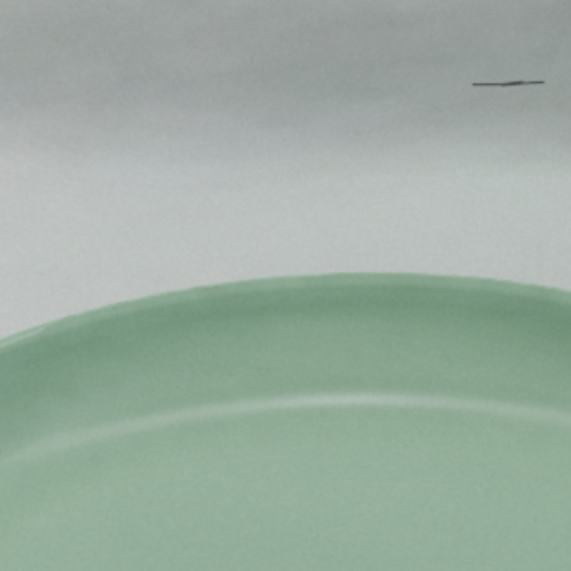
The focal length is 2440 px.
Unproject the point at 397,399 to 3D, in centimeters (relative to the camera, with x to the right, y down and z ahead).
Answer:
(2.3, 2.3, 49.3)

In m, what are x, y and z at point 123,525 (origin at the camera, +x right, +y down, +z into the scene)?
(-0.031, 0.046, 0.462)

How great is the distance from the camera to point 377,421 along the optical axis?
1.606ft

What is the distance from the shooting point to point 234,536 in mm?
456

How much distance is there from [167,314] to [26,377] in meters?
0.032

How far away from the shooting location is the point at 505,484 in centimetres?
46.5

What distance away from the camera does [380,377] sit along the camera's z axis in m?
0.497

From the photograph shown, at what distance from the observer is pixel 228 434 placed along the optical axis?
490 mm

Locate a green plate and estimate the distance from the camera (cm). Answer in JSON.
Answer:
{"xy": [418, 547], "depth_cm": 44.7}

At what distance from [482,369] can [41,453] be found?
9.0cm

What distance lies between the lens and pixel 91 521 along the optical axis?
18.28 inches

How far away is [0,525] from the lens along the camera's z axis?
0.466m

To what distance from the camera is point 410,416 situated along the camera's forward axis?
49.0cm

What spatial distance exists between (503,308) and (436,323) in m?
0.014
